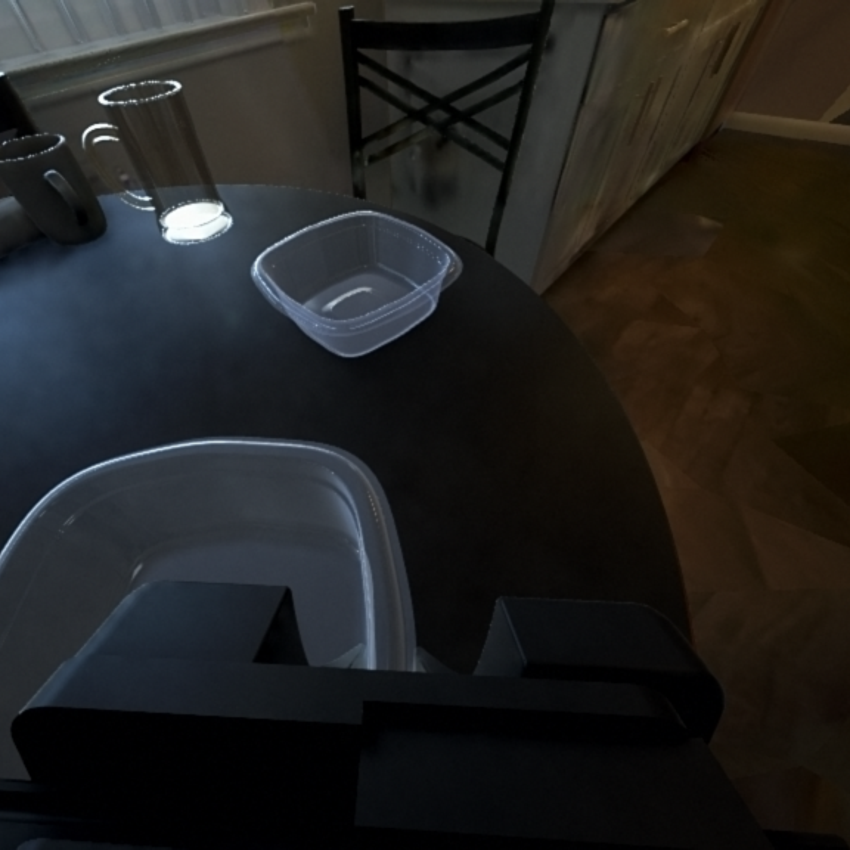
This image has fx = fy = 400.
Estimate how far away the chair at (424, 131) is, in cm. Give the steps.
Actual size ~ 43.0 cm
Edges: (348, 134), (525, 128)
Size in pixels = sqrt((525 - 348)**2 + (134 - 128)**2) = 177 px
Distance from the camera = focal length * actual size / size in pixels = 400 * 43.0 / 177 = 97.2 cm
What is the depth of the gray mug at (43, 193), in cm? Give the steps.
Actual size ~ 9.0 cm
Edges: (23, 210), (79, 166)
Size in pixels = sqrt((79 - 23)**2 + (210 - 166)**2) = 71 px
Distance from the camera = focal length * actual size / size in pixels = 400 * 9.0 / 71 = 50.7 cm
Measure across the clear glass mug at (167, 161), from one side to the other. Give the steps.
Actual size ~ 13.3 cm
Edges: (107, 185), (202, 148)
Size in pixels = sqrt((202 - 107)**2 + (185 - 148)**2) = 102 px
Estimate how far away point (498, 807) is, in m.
0.029
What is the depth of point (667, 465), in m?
1.118
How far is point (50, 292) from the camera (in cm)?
48.4
